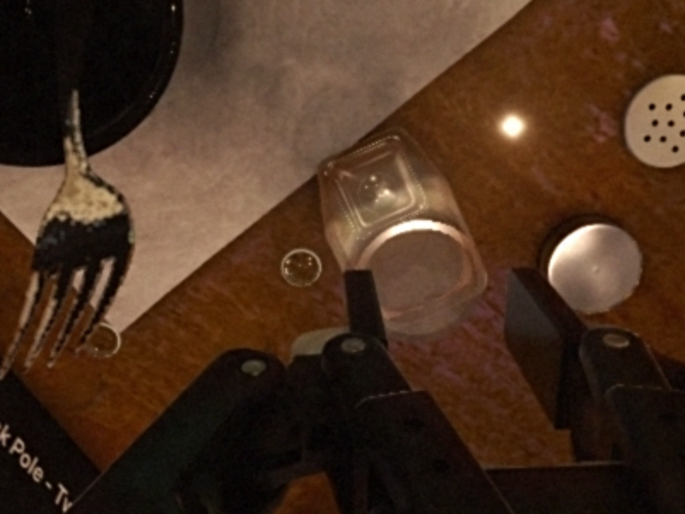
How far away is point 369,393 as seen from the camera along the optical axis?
112 mm

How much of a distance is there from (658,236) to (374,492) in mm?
245

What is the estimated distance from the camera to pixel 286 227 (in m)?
0.290

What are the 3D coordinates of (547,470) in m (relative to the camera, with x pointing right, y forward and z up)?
(0.029, 0.100, -0.030)

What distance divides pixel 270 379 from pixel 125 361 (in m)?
0.212

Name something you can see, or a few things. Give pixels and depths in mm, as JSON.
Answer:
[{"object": "bottle lid", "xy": [567, 253], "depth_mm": 288}, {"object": "fork", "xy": [96, 216], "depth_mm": 164}]

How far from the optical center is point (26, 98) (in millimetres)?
218

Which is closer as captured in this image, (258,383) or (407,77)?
(258,383)

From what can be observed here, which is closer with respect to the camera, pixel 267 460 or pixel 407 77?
pixel 267 460

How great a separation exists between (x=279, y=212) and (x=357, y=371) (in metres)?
0.176

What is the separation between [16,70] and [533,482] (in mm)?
216

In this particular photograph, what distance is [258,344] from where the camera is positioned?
0.309 meters

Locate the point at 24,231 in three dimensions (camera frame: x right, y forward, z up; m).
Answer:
(-0.130, 0.272, 0.011)

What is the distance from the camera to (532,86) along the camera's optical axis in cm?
27.3

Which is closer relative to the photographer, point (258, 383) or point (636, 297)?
point (258, 383)

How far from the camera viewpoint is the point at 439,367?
32.0cm

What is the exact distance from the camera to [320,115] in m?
0.269

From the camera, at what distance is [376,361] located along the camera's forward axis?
0.397 feet
